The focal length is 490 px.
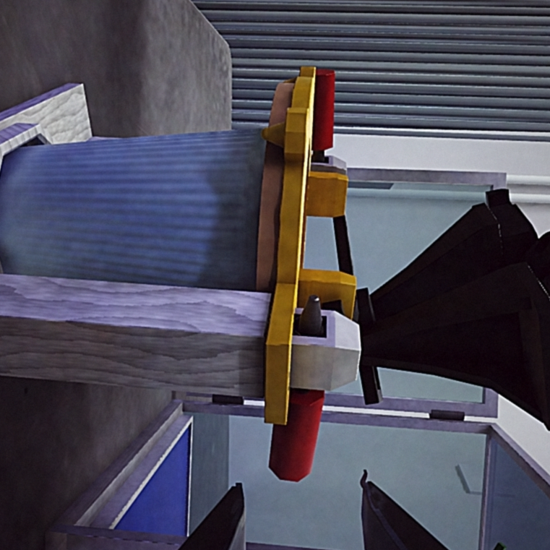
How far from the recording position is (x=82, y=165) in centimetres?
17.4

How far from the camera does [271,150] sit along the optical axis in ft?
0.475

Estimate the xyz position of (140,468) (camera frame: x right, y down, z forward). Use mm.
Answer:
(-96, 139, 353)

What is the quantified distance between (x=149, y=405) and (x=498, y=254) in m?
0.309

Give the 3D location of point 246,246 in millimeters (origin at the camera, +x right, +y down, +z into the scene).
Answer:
(-9, -9, 159)

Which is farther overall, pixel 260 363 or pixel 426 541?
pixel 260 363

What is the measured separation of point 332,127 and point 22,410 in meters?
0.198

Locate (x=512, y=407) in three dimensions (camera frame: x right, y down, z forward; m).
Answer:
(0.620, 0.348, 1.293)

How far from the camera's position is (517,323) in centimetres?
18.7

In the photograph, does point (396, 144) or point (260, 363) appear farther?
point (396, 144)

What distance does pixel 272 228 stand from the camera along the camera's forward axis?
0.141 metres

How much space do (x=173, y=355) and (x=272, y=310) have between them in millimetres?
29

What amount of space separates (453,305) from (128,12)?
289 millimetres

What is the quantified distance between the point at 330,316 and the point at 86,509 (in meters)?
0.222

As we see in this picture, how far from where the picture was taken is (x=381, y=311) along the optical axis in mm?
221

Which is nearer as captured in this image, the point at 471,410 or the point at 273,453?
the point at 273,453

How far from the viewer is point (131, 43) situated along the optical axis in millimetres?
337

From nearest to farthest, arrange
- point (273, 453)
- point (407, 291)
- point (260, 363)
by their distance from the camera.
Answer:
point (260, 363), point (273, 453), point (407, 291)

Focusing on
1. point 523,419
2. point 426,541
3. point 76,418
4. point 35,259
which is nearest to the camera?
point 426,541

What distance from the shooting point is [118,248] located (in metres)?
0.168

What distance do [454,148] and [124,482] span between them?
1238mm

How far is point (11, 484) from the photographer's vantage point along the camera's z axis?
0.225 metres

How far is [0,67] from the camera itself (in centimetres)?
20.3
